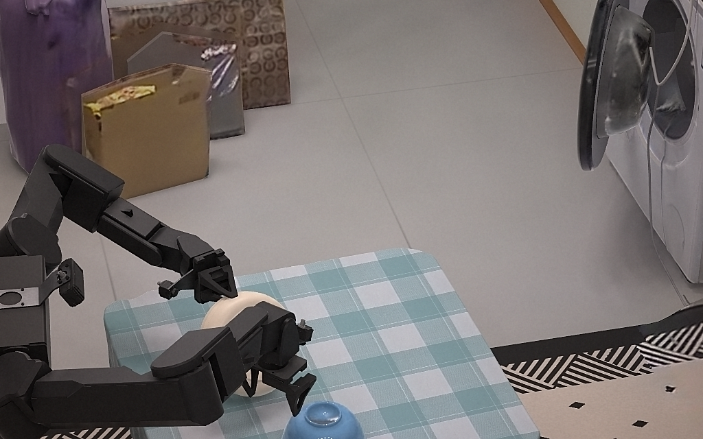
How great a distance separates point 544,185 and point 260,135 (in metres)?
0.795

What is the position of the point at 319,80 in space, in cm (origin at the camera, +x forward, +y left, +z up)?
(569.9, 9.1, 39.7)

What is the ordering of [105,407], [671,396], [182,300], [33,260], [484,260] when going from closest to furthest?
1. [105,407]
2. [33,260]
3. [182,300]
4. [671,396]
5. [484,260]

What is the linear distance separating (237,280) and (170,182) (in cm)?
113.0

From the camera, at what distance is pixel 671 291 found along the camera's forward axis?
486.7cm

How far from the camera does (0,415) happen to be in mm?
3255

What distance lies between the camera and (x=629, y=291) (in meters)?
4.865

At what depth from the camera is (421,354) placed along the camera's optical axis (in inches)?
155.56

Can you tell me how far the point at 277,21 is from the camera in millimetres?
5489

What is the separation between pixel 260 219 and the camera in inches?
201.76

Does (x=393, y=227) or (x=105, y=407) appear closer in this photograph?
(x=105, y=407)

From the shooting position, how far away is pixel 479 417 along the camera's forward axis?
12.442 ft

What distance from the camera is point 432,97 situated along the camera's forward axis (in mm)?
5623

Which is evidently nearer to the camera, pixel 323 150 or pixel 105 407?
pixel 105 407

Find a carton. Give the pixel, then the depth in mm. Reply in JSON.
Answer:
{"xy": [119, 124], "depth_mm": 5090}

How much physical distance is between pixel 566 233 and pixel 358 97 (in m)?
0.854

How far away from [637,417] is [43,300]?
1.597 metres

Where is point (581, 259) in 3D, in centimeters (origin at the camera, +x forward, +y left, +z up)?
(497.6, -57.4, -10.0)
